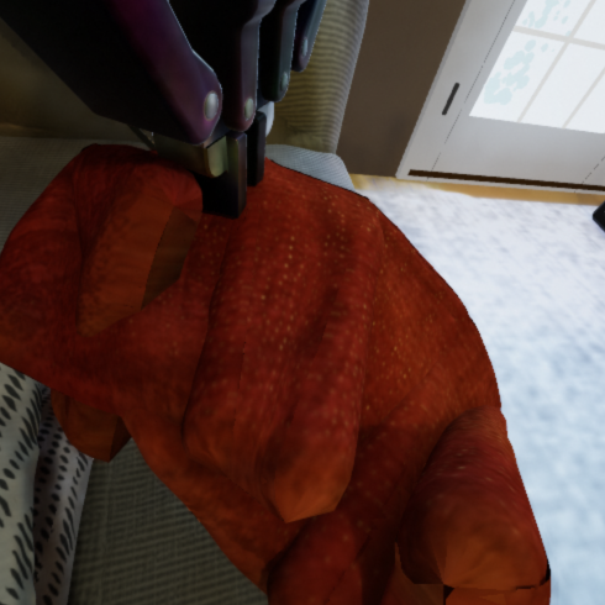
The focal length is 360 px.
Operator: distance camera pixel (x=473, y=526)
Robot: 0.067 m
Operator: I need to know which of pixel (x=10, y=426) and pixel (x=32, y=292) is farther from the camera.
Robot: Pixel (x=10, y=426)
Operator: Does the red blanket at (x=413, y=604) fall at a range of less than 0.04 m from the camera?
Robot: No
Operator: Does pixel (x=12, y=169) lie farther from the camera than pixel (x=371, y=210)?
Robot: Yes
